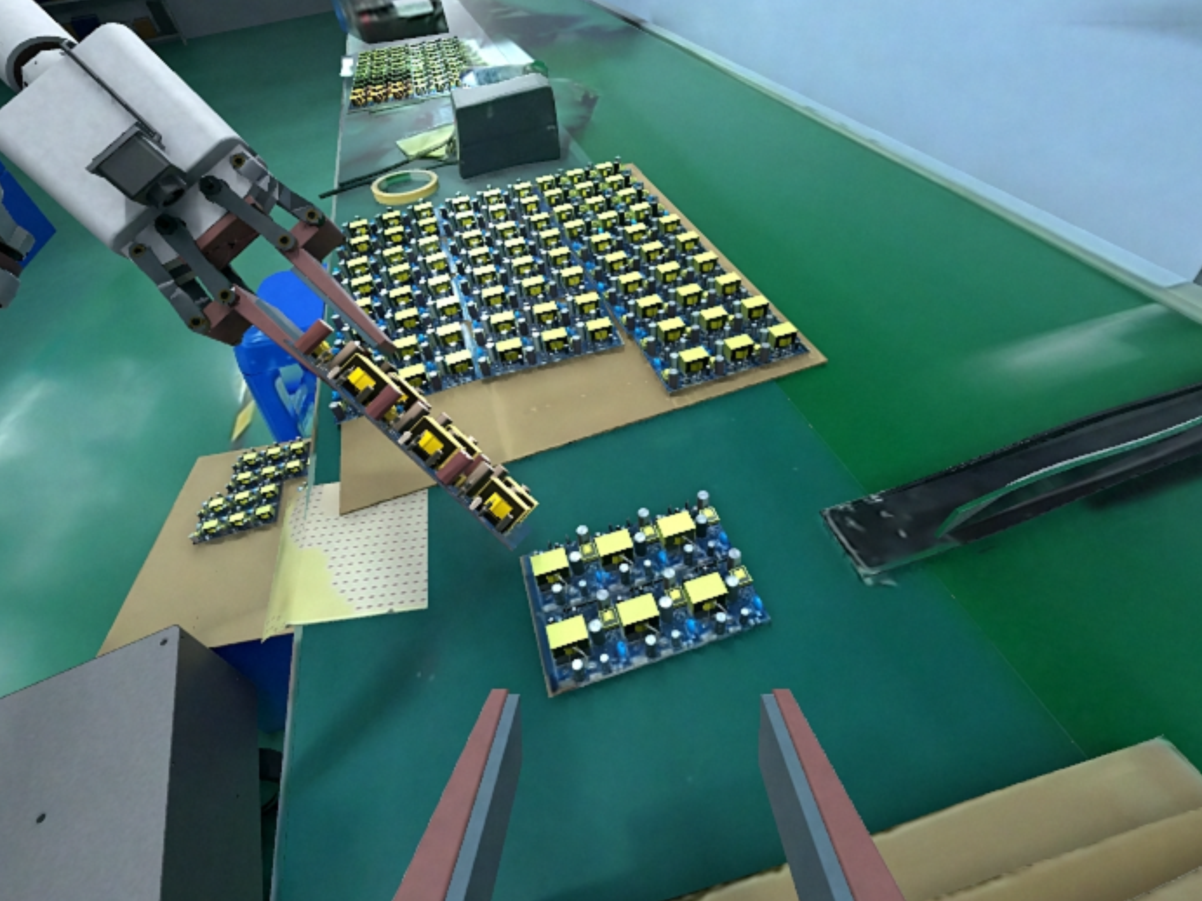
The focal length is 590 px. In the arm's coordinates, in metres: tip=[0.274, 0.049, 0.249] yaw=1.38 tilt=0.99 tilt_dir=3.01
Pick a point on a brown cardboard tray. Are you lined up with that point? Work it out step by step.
Brown cardboard tray: pixel (621, 376)
Going straight down, the gripper lands at: (666, 851)
Error right in the picture ≈ -0.020 m
Error up in the picture ≈ 0.343 m
Picture right, in the arm's axes = (cos(yaw), sin(yaw)) = (cos(1.38), sin(1.38)) = (0.190, 0.982)
Picture up, in the arm's axes = (-sin(yaw), cos(yaw)) = (-0.982, 0.190)
Move = error right * picture right + error up * picture up = -0.020 * (0.190, 0.982) + 0.343 * (-0.982, 0.190) = (-0.341, 0.046) m
Target = tip + move = (0.274, 0.049) + (-0.341, 0.046) = (-0.067, 0.095) m
Distance to move = sqrt((-0.341)^2 + 0.046^2) = 0.344 m
Lined up (within 0.02 m)? 0.344 >= 0.02, so no
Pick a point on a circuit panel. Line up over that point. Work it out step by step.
Circuit panel: pixel (647, 621)
Going straight down, the gripper lands at: (666, 851)
Error right in the picture ≈ -0.004 m
Error up in the picture ≈ 0.106 m
Picture right, in the arm's axes = (cos(yaw), sin(yaw)) = (cos(1.38), sin(1.38)) = (0.190, 0.982)
Picture up, in the arm's axes = (-sin(yaw), cos(yaw)) = (-0.982, 0.190)
Move = error right * picture right + error up * picture up = -0.004 * (0.190, 0.982) + 0.106 * (-0.982, 0.190) = (-0.105, 0.016) m
Target = tip + move = (0.274, 0.049) + (-0.105, 0.016) = (0.169, 0.065) m
Distance to move = sqrt((-0.105)^2 + 0.016^2) = 0.106 m
Lined up before the move (within 0.02 m)? 0.106 >= 0.02, so no
